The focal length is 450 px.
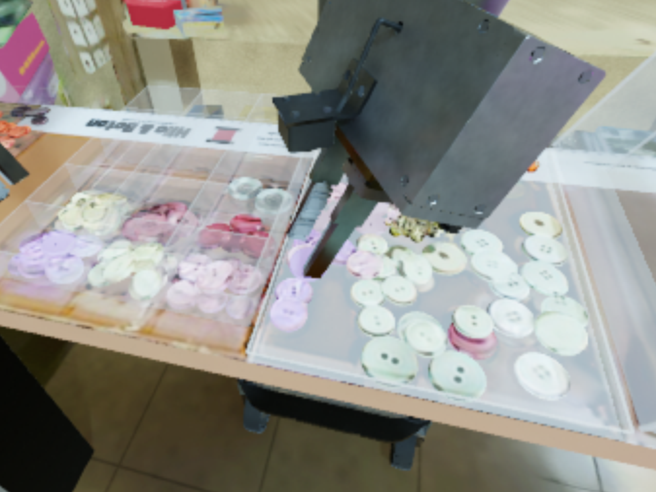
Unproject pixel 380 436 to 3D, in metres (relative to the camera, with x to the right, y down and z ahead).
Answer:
(0.104, 0.403, 1.000)

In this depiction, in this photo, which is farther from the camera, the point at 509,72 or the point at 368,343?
the point at 368,343

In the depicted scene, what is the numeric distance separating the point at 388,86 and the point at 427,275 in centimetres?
13.6

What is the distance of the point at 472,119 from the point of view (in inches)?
6.16

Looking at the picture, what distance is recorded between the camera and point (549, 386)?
245 millimetres

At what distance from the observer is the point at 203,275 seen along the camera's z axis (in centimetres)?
28.2

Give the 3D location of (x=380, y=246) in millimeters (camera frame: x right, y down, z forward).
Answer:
(34, -1, 311)

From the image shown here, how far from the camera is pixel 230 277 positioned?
10.84 inches

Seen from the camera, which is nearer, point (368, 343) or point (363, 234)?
point (368, 343)

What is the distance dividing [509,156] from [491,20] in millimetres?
50

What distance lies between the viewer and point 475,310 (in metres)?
0.27

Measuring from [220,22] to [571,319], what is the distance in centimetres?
103.9

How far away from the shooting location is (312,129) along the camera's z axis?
0.684 feet

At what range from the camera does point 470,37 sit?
6.26 inches

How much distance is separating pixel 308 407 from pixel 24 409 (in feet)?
1.98

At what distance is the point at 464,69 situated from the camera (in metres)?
0.16

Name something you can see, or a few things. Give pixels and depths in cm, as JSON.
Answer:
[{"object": "loose button", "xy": [534, 366], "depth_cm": 25.2}, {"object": "clear organizer tray", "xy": [183, 154], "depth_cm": 36.4}]
